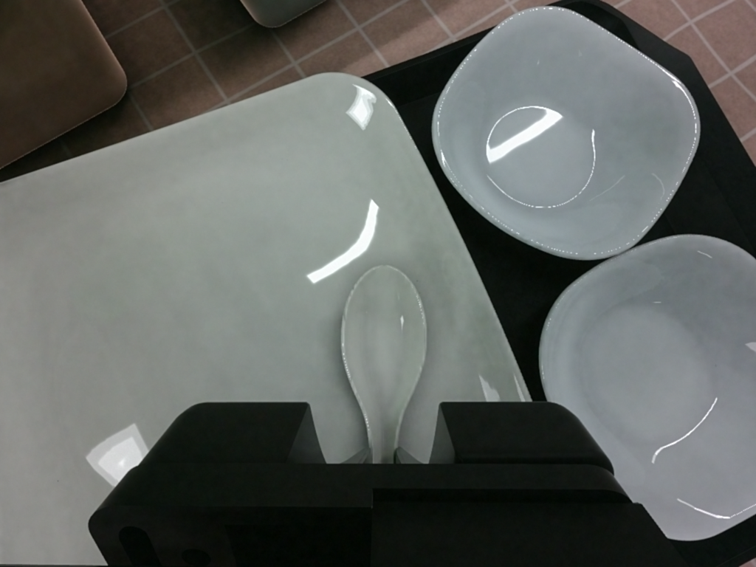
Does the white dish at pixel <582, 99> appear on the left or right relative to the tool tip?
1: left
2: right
2
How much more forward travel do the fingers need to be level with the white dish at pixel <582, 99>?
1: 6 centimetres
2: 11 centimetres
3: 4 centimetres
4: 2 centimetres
2
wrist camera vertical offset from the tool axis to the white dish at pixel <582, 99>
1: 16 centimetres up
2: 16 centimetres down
1
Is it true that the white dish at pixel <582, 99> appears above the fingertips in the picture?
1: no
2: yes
2
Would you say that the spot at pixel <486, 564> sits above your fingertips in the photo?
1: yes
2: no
2
